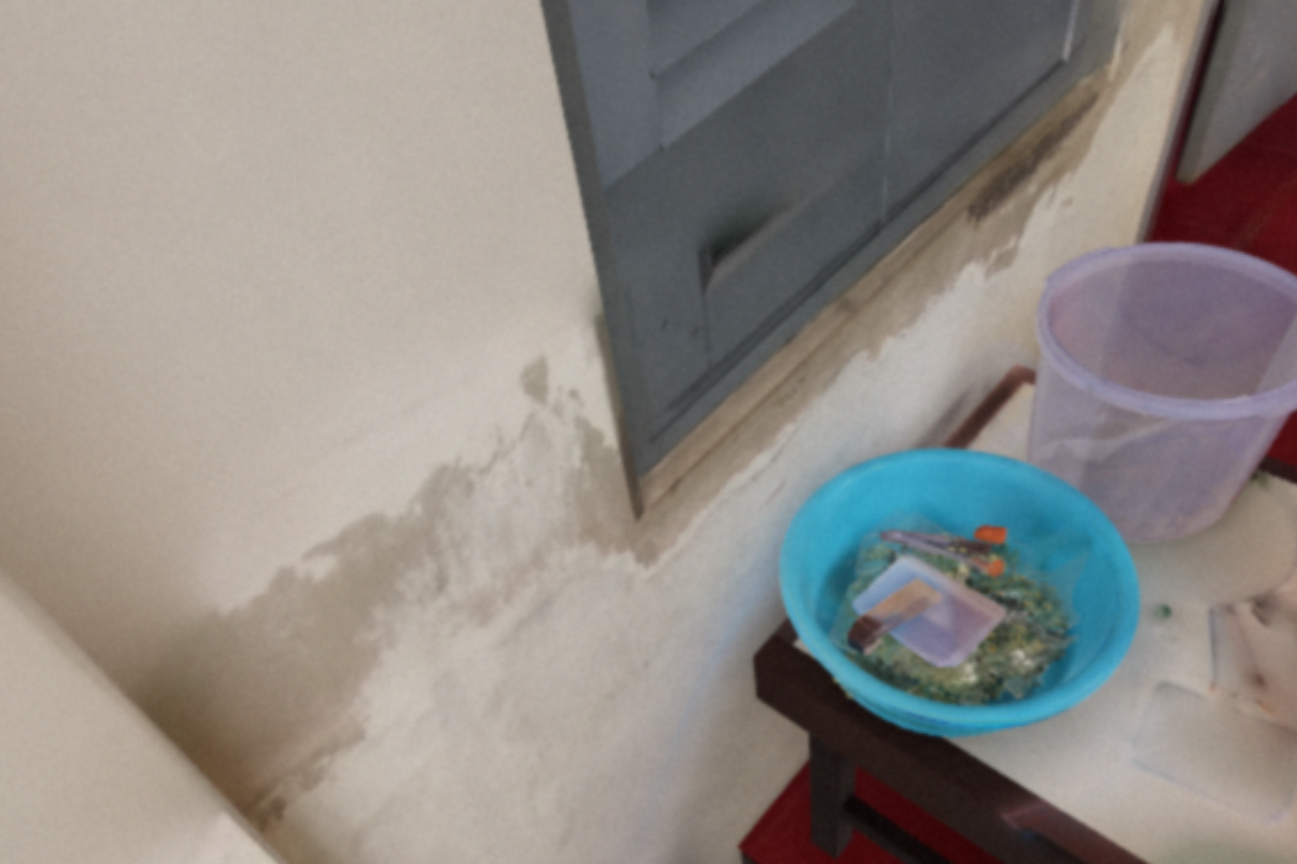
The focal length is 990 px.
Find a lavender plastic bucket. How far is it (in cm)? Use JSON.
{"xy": [1176, 445], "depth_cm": 73.1}
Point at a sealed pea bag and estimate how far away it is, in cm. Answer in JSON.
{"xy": [965, 677], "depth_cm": 71.5}
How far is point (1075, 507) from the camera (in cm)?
75.2
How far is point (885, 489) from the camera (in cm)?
82.3
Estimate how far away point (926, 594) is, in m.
0.74
